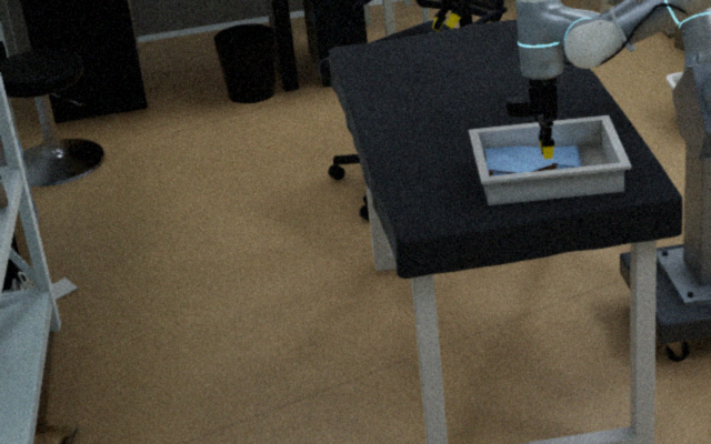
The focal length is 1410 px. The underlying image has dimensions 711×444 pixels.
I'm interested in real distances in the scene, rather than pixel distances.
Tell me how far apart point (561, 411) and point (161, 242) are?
1659 millimetres

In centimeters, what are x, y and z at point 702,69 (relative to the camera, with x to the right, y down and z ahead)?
(91.5, -40.3, 372.0)

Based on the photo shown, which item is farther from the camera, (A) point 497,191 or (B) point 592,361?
(B) point 592,361

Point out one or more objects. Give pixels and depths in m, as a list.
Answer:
- tub (608, 179): 3.319 m

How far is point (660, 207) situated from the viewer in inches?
129.30

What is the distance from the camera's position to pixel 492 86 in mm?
3920

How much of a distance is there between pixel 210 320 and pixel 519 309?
96.2 centimetres

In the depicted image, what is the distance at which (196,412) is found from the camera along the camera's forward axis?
13.170ft

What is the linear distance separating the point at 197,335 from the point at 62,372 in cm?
41.9

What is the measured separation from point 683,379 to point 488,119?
3.035 ft

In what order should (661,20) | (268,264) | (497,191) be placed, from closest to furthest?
1. (661,20)
2. (497,191)
3. (268,264)

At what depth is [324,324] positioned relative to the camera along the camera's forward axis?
433.8cm

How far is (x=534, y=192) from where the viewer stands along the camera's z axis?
333.0 cm

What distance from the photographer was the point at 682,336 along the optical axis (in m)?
3.921

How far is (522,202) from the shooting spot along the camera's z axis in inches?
131.49

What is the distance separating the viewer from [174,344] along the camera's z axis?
4.322 metres

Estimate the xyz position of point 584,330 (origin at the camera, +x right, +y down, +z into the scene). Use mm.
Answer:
(679, 321, 4179)

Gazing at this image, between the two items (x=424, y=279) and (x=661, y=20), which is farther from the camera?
(x=424, y=279)
